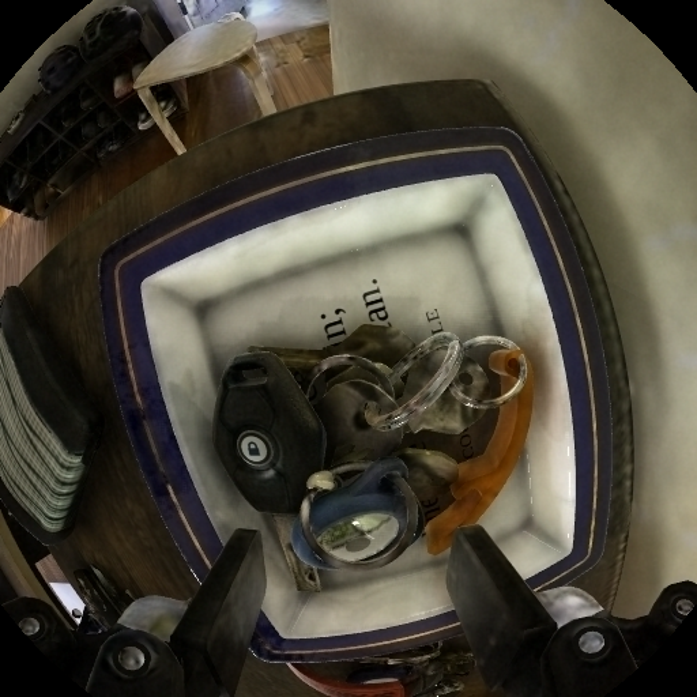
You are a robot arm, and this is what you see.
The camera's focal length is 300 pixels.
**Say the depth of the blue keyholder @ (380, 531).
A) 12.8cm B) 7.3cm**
B)

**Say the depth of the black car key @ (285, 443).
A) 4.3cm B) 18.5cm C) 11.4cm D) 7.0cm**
D)

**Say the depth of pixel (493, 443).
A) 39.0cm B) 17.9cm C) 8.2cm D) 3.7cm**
C)

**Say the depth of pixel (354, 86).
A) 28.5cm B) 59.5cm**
A)

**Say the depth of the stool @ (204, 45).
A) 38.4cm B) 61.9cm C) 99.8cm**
A)

